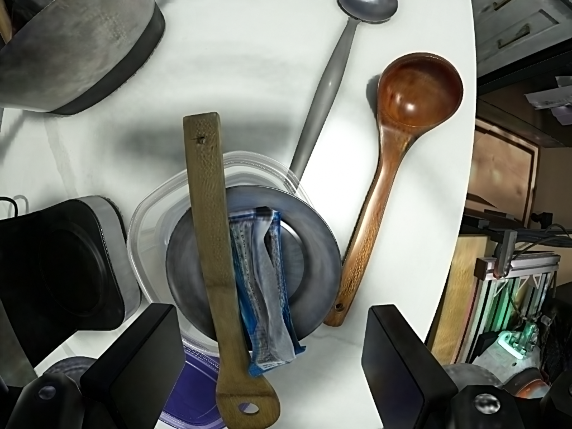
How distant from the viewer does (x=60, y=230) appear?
0.710ft

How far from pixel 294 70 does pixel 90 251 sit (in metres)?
0.26

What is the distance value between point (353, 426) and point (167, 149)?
1.397ft

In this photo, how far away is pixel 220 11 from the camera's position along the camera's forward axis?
0.758ft

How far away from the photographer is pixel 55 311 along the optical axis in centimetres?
23.0

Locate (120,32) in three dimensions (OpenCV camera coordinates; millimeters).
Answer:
(-138, -152, 167)

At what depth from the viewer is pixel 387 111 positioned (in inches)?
9.16

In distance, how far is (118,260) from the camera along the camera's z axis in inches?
9.25

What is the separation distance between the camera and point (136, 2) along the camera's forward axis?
0.16 meters

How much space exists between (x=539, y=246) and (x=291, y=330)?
25.69 inches

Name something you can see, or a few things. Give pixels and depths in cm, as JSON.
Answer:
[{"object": "brown wooden spoon", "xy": [414, 80], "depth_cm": 21.6}, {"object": "metal utensil", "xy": [309, 129], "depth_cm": 24.4}, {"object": "blue packet", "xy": [261, 309], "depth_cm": 19.3}, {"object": "light wooden utensil", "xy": [204, 160], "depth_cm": 17.6}]

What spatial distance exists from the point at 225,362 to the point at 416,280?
0.21m

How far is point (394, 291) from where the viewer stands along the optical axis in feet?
0.90

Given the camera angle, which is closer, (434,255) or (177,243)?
(177,243)

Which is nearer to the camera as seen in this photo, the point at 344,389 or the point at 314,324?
the point at 314,324

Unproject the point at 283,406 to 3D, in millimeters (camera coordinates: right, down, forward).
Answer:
(-3, 247, 297)

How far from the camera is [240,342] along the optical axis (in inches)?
7.76

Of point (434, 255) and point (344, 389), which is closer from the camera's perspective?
point (434, 255)
